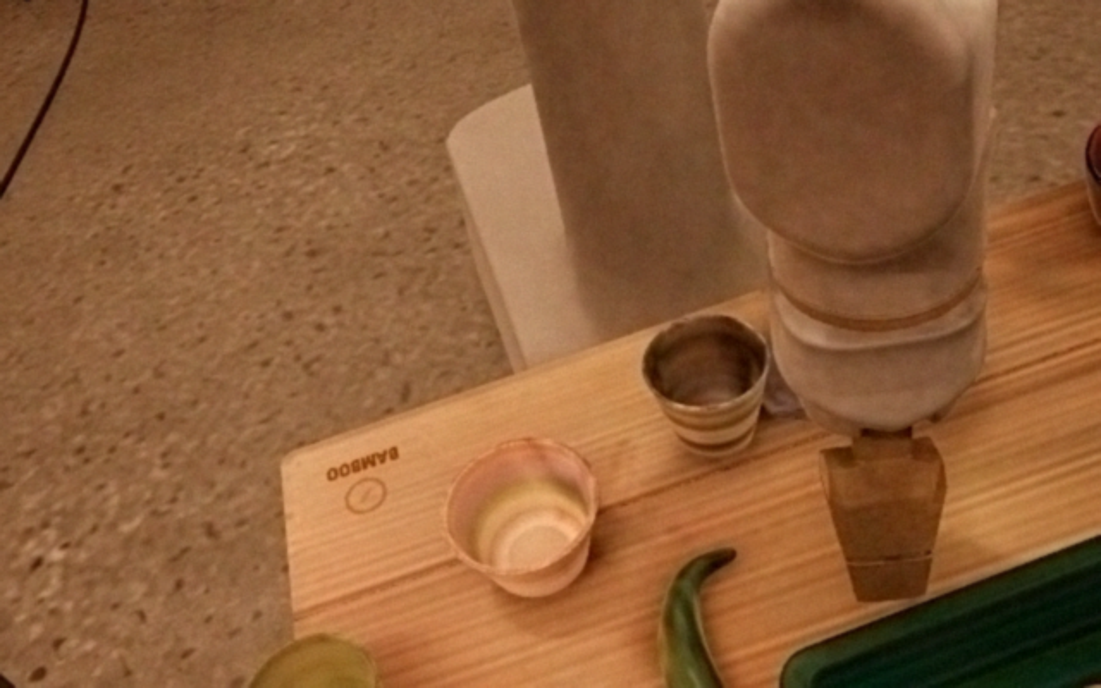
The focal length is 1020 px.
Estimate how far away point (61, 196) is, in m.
1.971
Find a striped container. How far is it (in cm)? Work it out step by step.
Pixel: (725, 396)
Endpoints: (686, 449), (717, 314)
Apparent size = √((717 − 686)² + (449 − 314)²) = 139 px
Physical size ≈ 9.0 cm
Distance = focal length × physical size / apparent size = 1020 × 9.0 / 139 = 66.0 cm
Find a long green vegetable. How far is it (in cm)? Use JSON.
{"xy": [683, 657], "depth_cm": 55.7}
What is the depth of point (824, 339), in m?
0.369
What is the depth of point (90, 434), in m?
1.494
